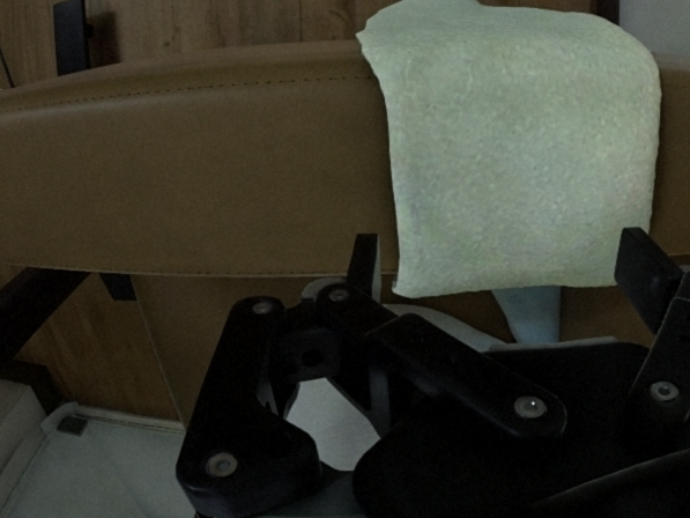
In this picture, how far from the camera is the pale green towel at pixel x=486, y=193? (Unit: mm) 193 mm
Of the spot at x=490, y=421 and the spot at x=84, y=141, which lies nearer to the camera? The spot at x=490, y=421
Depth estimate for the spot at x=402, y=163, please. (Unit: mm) 191 mm
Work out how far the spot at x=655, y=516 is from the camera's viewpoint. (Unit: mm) 31 mm
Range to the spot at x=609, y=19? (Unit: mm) 670 mm
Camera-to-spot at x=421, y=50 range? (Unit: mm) 180 mm
